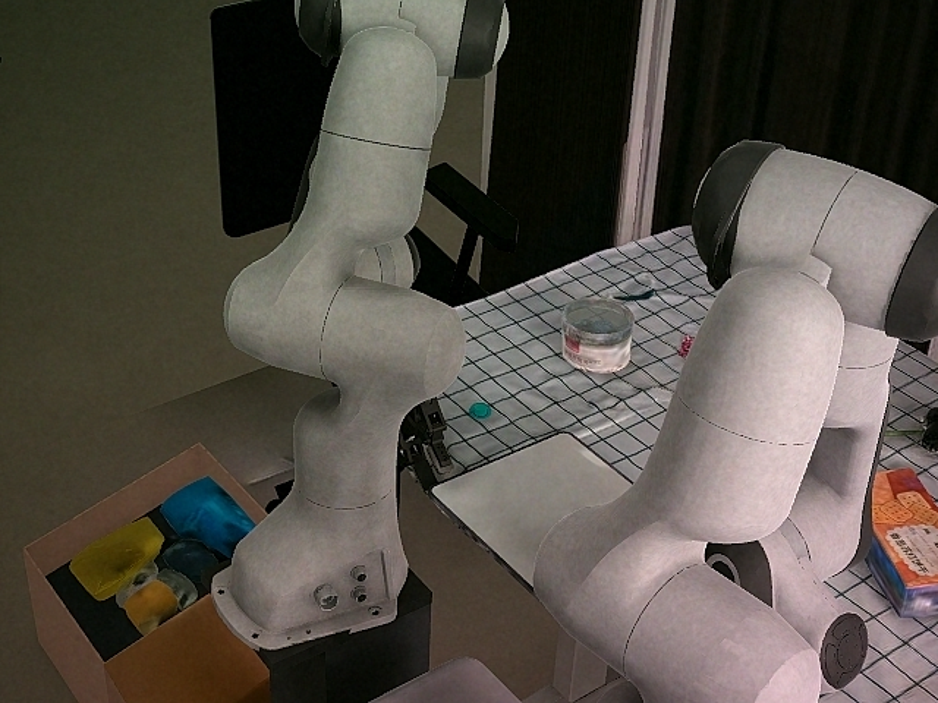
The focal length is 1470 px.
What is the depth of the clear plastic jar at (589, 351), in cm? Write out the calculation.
Physical size ~ 9.4 cm
Edges: (562, 349), (630, 355)
Size in the image = sqrt((630 - 562)**2 + (355 - 349)**2) = 68 px
Depth = focal length * physical size / size in the image = 1470 * 9.4 / 68 = 203.2 cm
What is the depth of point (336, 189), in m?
1.415
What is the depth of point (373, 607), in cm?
162.1
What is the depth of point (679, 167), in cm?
262.0
